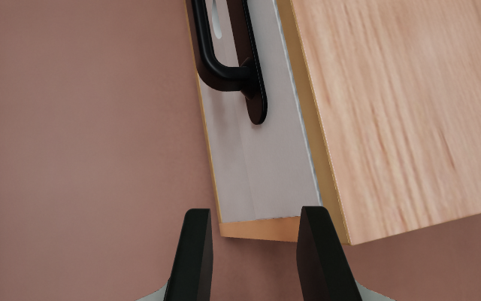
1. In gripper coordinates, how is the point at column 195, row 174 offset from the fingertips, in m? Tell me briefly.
Go 0.05 m left, 0.11 m down and 0.20 m forward.
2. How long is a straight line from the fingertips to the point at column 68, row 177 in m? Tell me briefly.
approx 0.25 m
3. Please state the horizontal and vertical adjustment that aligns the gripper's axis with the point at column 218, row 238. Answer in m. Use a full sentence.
It's 0.03 m left and 0.16 m down in the gripper's frame.
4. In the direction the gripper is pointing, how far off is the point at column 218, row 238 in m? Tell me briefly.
0.16 m more.
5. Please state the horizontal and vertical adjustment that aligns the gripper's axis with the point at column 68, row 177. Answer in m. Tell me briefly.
Move 0.16 m left and 0.09 m down.
